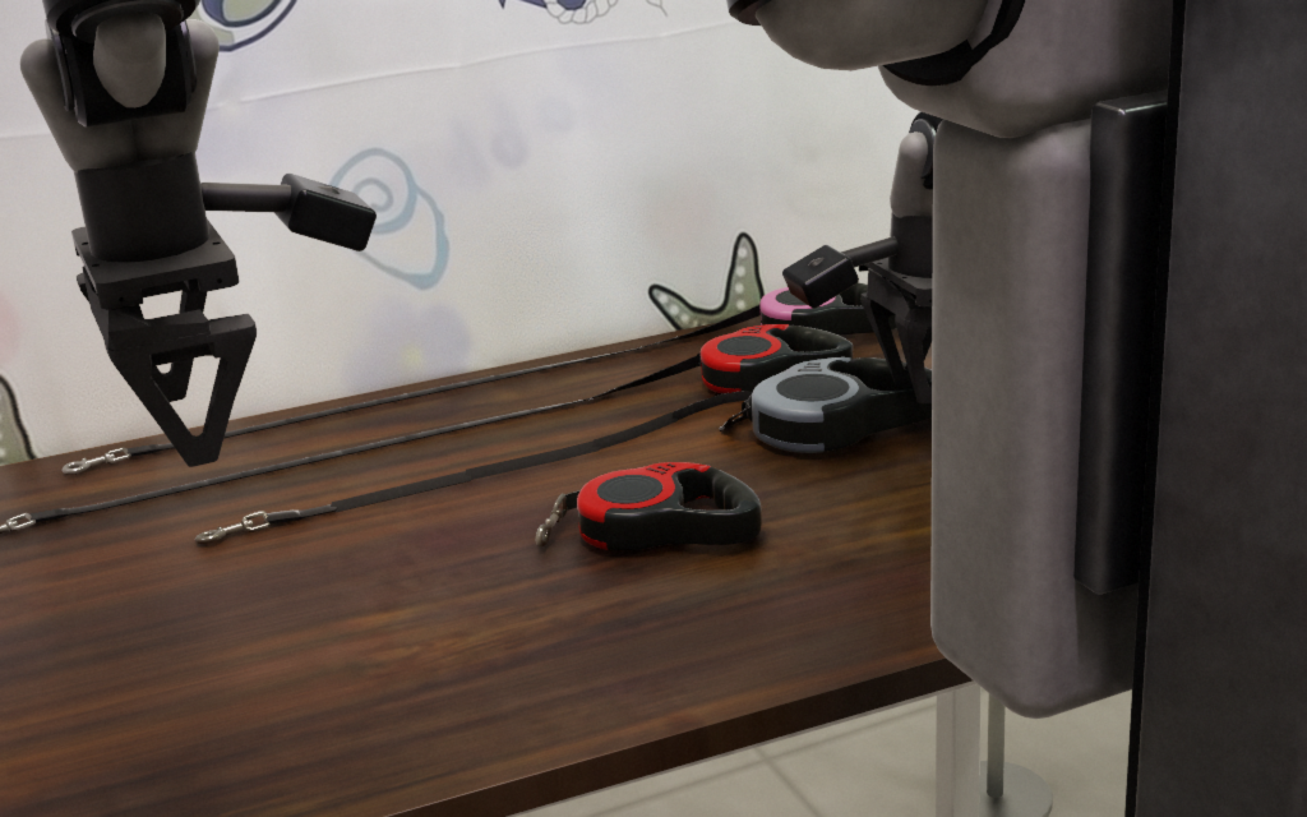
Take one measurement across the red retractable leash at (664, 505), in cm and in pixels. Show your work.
True span: about 14.8 cm
Edge pixels: (551, 513), (759, 499)
Span in pixels = sqrt((759 - 551)^2 + (513 - 499)^2) = 208 px
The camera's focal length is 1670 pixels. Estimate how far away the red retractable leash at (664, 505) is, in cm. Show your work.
Distance from the camera = focal length * true span / span in pixels = 1670 * 14.8 / 208 = 118.8 cm
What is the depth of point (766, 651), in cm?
101.9
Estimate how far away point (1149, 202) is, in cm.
68.2
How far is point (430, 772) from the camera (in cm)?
92.4
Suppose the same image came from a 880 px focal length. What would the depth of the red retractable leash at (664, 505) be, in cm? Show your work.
Distance from the camera = focal length * true span / span in pixels = 880 * 14.8 / 208 = 62.6 cm
